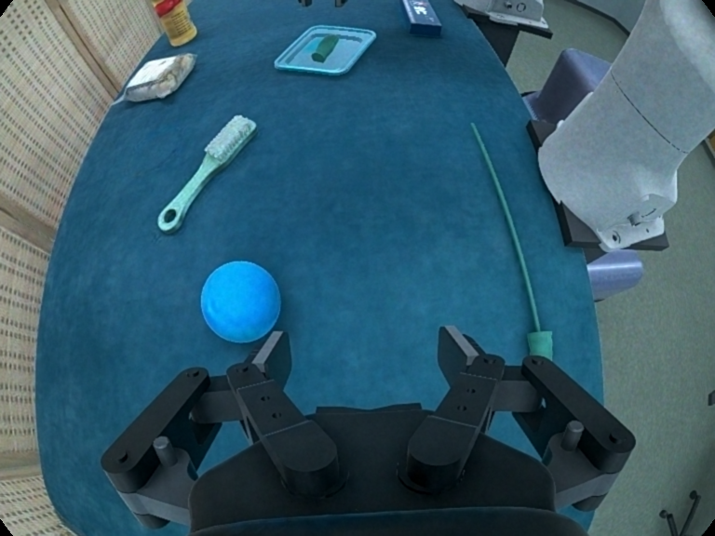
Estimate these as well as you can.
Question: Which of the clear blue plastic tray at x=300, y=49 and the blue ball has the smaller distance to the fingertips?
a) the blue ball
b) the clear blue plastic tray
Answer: a) the blue ball

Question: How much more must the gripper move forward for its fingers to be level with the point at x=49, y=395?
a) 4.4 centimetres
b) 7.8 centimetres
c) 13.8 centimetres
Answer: a) 4.4 centimetres

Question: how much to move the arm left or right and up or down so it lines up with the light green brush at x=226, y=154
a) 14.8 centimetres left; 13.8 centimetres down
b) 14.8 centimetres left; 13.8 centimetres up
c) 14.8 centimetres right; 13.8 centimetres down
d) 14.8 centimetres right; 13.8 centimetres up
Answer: b) 14.8 centimetres left; 13.8 centimetres up

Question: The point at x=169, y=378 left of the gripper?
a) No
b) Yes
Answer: b) Yes

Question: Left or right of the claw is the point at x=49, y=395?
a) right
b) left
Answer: b) left

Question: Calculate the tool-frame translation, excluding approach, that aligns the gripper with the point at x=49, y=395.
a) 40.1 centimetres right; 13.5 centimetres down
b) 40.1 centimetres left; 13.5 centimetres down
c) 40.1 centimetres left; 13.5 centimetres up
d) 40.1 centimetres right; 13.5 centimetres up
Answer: b) 40.1 centimetres left; 13.5 centimetres down

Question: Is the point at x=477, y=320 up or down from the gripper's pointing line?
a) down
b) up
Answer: a) down

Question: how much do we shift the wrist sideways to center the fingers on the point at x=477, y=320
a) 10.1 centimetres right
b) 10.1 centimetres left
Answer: a) 10.1 centimetres right

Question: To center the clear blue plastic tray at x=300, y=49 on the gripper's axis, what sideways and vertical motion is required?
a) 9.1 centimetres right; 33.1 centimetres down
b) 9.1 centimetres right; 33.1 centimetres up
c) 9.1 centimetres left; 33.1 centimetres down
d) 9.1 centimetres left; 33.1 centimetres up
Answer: d) 9.1 centimetres left; 33.1 centimetres up

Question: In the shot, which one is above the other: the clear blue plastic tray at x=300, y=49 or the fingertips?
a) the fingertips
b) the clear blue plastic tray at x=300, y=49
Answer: b) the clear blue plastic tray at x=300, y=49

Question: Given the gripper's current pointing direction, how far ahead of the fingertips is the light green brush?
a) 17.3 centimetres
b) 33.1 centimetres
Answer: a) 17.3 centimetres

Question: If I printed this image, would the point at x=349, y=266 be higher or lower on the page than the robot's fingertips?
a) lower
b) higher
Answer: b) higher

